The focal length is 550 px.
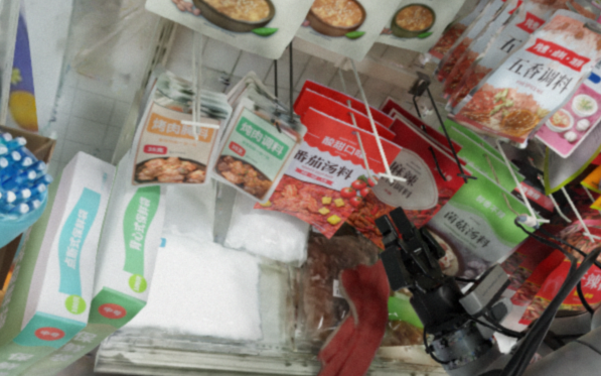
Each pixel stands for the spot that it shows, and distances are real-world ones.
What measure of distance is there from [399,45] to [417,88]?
0.222 meters

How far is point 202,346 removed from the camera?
887mm

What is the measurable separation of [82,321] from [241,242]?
12.43 inches

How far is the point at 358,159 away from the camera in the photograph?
0.823 meters

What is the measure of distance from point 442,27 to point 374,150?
0.650ft

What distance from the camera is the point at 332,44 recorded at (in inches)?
25.33

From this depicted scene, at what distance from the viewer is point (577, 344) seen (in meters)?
0.271

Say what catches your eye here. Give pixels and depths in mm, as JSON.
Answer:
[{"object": "spice packet", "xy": [538, 70], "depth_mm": 625}]

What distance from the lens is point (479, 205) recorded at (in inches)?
34.49

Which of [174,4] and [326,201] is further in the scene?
[326,201]

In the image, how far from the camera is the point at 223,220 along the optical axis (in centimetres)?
103.2

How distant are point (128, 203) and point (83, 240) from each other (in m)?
0.077

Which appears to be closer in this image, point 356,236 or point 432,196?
point 432,196

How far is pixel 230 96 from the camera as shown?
0.803 metres

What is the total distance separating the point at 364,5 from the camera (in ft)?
1.965

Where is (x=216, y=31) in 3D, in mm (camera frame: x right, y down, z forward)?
(-81, -152, 543)

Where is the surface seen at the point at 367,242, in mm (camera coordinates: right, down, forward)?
(136, 109, 1089)

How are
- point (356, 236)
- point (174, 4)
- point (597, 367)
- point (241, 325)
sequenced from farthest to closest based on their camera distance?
point (356, 236), point (241, 325), point (174, 4), point (597, 367)
